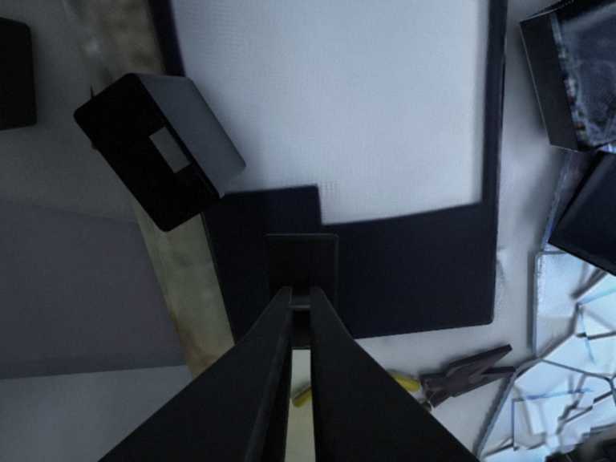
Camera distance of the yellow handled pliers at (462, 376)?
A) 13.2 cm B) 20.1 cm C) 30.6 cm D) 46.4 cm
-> B
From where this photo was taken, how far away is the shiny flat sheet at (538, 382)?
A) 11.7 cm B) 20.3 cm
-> B
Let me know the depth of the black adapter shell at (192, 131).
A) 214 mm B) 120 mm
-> B
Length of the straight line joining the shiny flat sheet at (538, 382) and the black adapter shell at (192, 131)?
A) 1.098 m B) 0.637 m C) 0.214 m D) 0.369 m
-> C
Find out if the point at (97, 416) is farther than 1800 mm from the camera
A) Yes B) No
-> B
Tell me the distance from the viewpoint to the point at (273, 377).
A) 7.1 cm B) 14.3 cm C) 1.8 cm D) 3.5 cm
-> A
